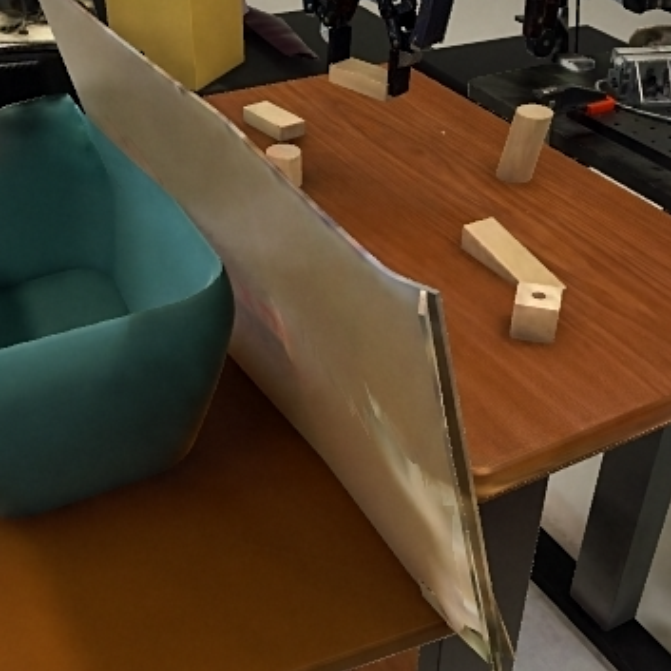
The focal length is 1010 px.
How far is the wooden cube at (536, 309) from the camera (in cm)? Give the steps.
True span: about 3.9 cm
Endpoints: (531, 342), (540, 285)
Span in pixels = sqrt((540 - 531)^2 + (342 - 285)^2) = 58 px
Depth = focal length * true span / span in pixels = 1010 * 3.9 / 58 = 67.9 cm
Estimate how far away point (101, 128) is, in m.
0.883
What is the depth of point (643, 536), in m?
1.296
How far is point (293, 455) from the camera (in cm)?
79.6
